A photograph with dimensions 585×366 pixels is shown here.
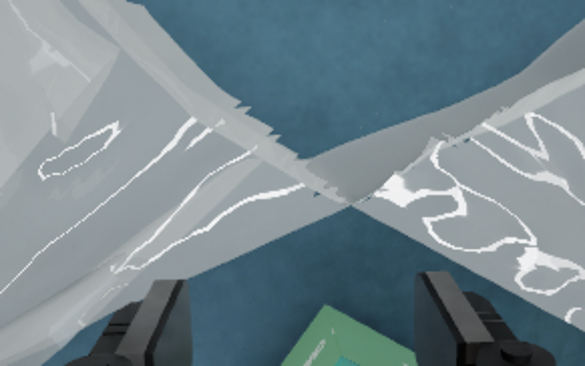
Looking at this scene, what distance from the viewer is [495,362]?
10.8cm

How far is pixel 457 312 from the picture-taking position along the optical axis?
129 mm

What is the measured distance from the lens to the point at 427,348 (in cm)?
14.2

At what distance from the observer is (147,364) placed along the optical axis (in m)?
0.117

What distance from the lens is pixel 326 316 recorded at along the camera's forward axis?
0.327 metres

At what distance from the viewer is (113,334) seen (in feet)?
0.440

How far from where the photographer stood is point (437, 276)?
146mm

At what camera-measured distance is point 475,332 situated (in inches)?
4.74

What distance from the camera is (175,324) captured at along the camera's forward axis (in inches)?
5.42
